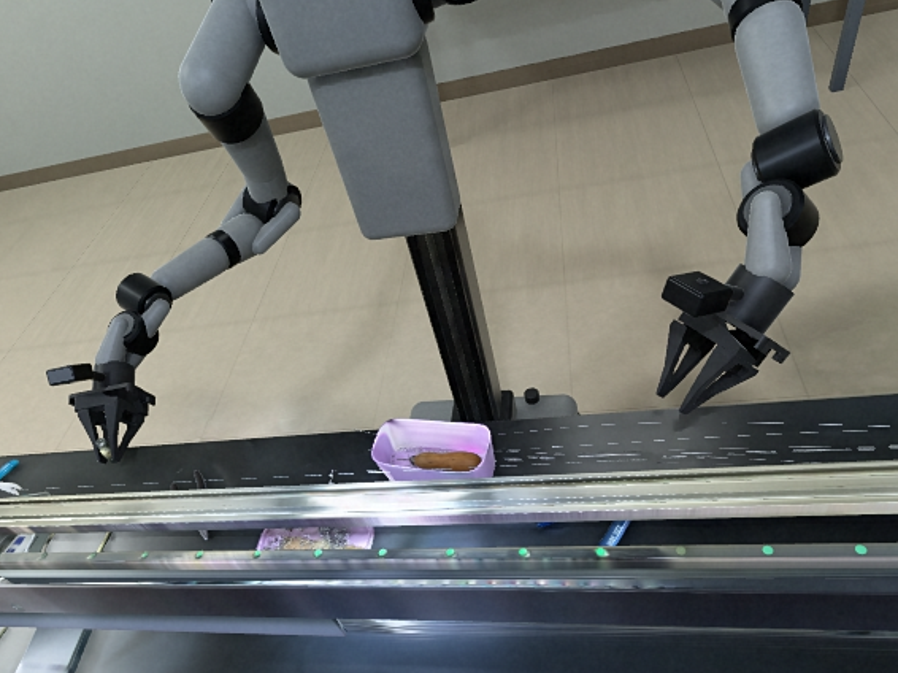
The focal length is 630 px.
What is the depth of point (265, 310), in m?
2.654
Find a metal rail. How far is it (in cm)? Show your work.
Position in the image: (495, 500)
Endpoints: (421, 481), (423, 525)
Apparent size = √((423 - 421)² + (525 - 481)²) = 44 px
Physical size ≈ 4.5 cm
Distance from the camera = focal length · physical size / apparent size = 630 · 4.5 / 44 = 64.4 cm
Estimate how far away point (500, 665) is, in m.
0.609
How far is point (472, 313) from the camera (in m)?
1.331
